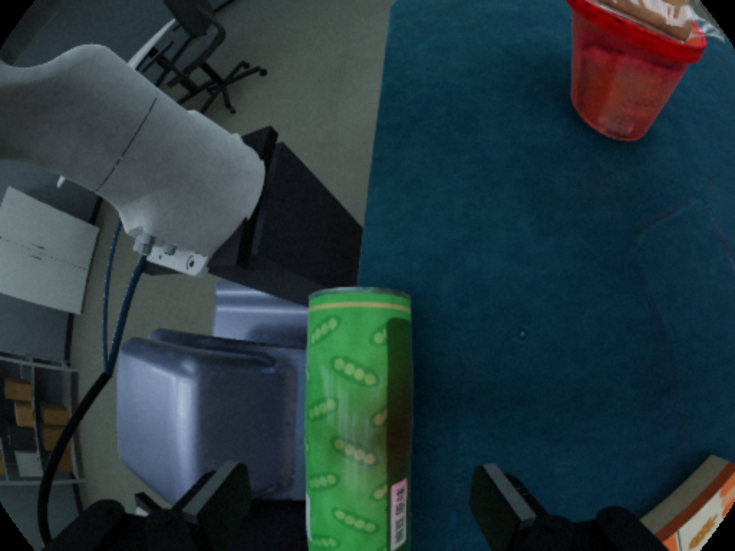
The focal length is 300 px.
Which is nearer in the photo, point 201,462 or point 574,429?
point 574,429

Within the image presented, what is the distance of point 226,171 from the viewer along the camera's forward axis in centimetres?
24.5

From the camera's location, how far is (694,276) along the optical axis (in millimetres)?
131

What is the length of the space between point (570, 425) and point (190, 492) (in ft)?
0.695

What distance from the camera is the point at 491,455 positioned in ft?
0.532

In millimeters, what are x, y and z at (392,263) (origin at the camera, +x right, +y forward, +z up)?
(19, 224, 9)

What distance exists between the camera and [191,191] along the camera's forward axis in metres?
0.223

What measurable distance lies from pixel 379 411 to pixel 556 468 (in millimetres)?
136

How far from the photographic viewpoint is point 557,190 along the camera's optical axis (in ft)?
0.627

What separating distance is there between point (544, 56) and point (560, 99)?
0.076 metres

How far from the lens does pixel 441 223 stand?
218 mm

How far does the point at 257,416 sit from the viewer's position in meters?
0.317

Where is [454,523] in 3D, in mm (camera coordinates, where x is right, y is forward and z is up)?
(62, 154, -177)

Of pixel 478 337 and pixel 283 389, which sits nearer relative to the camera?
pixel 478 337

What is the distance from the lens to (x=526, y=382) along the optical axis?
16.8 cm

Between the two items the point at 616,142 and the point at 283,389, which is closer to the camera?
the point at 616,142

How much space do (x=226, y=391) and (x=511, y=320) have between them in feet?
0.921
